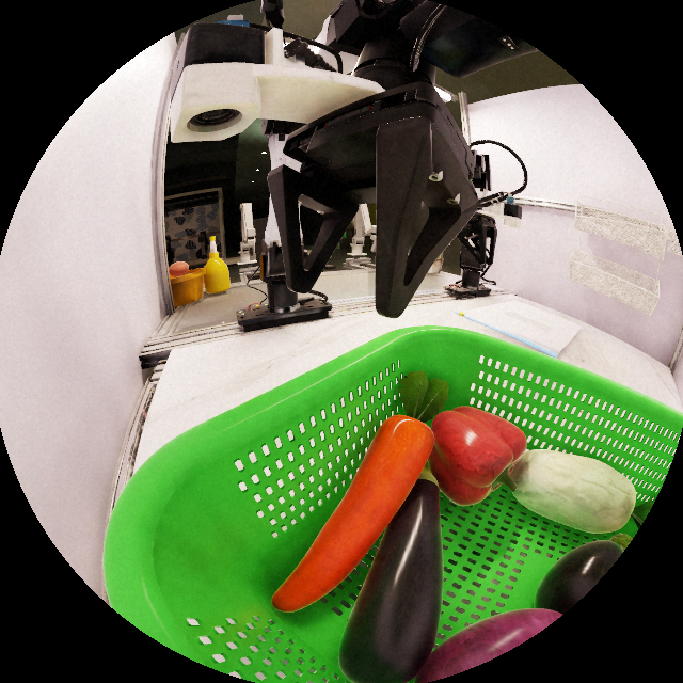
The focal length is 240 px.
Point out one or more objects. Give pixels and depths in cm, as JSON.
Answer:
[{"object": "yellow spray bottle", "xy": [213, 284], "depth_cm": 74.1}, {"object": "red bell pepper", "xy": [459, 447], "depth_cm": 12.5}, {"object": "white long radish", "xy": [549, 496], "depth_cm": 9.6}, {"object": "green plastic basket", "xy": [186, 566], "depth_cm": 4.8}, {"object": "orange carrot", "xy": [347, 537], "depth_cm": 9.3}]

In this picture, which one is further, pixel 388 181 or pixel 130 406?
pixel 130 406

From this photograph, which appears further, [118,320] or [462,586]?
[118,320]

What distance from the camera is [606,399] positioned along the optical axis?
95mm

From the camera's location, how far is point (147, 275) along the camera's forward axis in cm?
44.2

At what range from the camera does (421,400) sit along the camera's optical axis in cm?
16.3

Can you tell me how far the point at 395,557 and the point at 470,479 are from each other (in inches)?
2.54

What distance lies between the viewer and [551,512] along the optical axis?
93mm

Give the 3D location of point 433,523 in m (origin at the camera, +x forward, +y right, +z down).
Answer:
(0.098, 0.050, 0.098)

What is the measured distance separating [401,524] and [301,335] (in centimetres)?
35.7

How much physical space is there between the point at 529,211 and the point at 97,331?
124.7 cm

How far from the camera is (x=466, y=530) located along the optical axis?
0.117 m

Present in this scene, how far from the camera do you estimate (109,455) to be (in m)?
0.173

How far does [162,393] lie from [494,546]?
0.383 metres

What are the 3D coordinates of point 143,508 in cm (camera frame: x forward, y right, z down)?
(4.7, -6.6, 5.5)

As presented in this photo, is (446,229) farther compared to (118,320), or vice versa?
(118,320)

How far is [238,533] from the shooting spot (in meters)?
0.086

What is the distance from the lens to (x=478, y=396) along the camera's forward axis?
0.172 m
